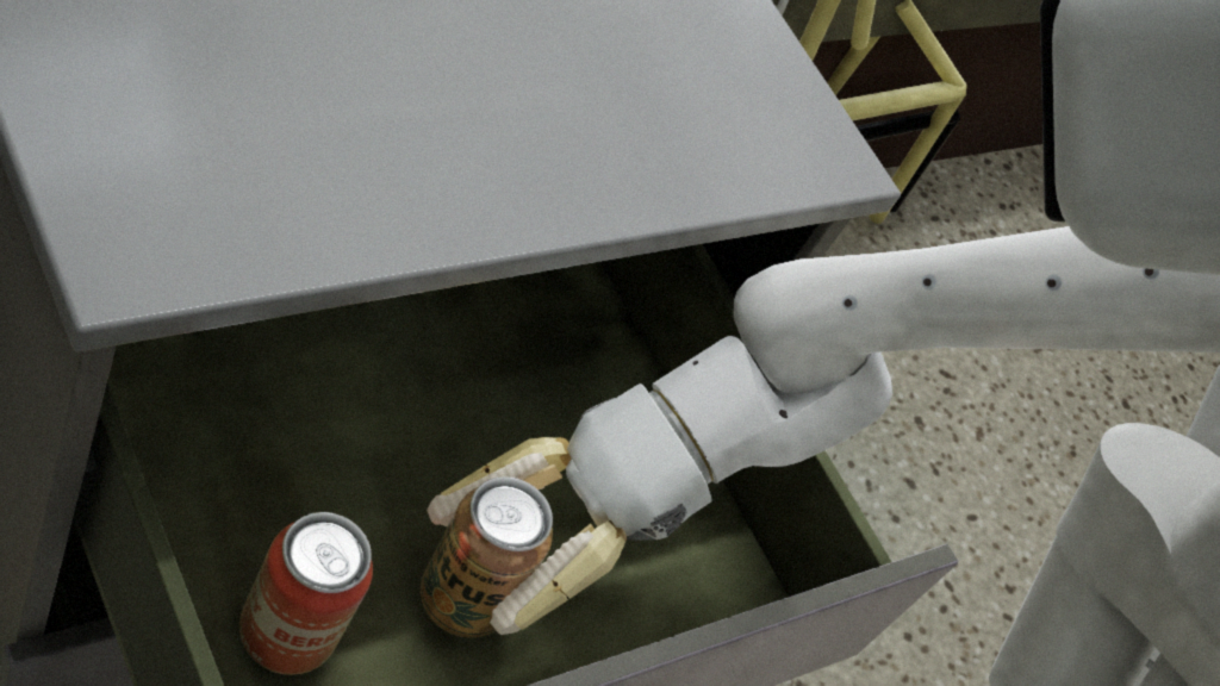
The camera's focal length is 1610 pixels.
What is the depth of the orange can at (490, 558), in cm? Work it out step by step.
Real span ≈ 6.2 cm
Edges: (443, 535), (527, 577)
Apparent span = sqrt((527 - 443)^2 + (577 - 535)^2) = 94 px
Depth = focal length * real span / apparent span = 1610 * 6.2 / 94 = 106.2 cm
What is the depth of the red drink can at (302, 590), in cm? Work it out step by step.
Real span ≈ 6.3 cm
Edges: (259, 569), (352, 616)
Apparent span = sqrt((352 - 259)^2 + (616 - 569)^2) = 104 px
Depth = focal length * real span / apparent span = 1610 * 6.3 / 104 = 97.5 cm
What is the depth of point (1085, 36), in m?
0.48
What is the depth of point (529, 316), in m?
1.31
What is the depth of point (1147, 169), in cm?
46.9
